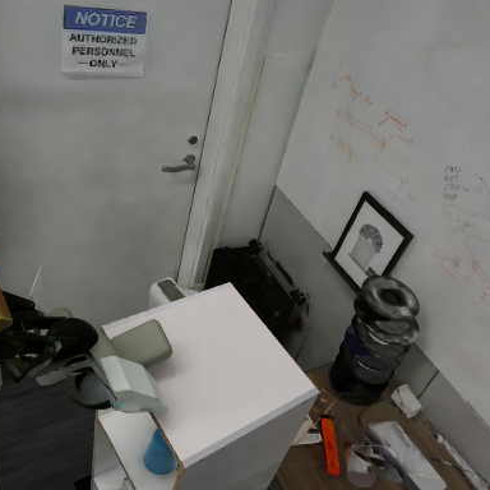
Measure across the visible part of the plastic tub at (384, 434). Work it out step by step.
Actual span ≈ 11.2 cm
Opposite edges: (390, 469), (417, 448)
Span in pixels = √((417 − 390)² + (469 − 448)²) = 34 px
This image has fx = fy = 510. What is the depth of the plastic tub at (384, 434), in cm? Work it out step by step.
Distance from the camera = focal length × actual span / span in pixels = 510 × 11.2 / 34 = 168.0 cm
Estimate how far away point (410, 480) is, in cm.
158.5
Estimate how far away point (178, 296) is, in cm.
237.6
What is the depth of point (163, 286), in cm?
237.2
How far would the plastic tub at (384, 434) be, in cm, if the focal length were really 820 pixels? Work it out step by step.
Distance from the camera = focal length × actual span / span in pixels = 820 × 11.2 / 34 = 270.1 cm
